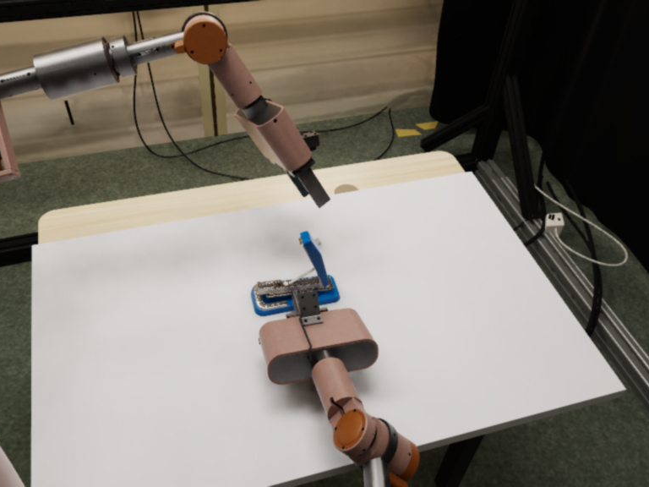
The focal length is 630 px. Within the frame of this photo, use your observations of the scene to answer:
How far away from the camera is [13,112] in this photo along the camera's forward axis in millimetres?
2032

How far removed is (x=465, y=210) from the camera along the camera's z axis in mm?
1156

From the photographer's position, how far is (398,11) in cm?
221.7

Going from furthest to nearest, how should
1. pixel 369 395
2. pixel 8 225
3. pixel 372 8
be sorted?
pixel 372 8 → pixel 8 225 → pixel 369 395

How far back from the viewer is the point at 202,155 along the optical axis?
2257mm

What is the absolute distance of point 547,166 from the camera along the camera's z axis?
225.7cm

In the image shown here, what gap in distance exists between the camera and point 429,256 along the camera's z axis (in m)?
1.069

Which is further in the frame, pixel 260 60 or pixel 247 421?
pixel 260 60

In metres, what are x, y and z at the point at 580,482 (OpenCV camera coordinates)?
(0.604, 0.564, 1.489)

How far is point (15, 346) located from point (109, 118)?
0.859m

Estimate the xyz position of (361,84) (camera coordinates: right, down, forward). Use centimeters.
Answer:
(13.9, -60.1, 239.0)

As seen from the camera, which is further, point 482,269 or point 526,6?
point 526,6

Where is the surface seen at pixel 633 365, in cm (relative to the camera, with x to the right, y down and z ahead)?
(81.2, 32.1, 165.5)

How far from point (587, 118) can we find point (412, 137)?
641 millimetres

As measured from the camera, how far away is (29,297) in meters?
1.774

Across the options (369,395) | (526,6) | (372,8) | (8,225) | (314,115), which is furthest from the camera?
(314,115)

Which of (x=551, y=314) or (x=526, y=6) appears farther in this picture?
(x=526, y=6)

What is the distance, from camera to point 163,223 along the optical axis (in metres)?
1.087

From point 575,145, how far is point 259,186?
52.00 inches

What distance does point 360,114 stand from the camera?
2.486 meters

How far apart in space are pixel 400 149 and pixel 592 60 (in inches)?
28.00

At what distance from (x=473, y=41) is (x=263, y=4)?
0.714 m

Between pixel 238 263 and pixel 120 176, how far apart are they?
4.187ft
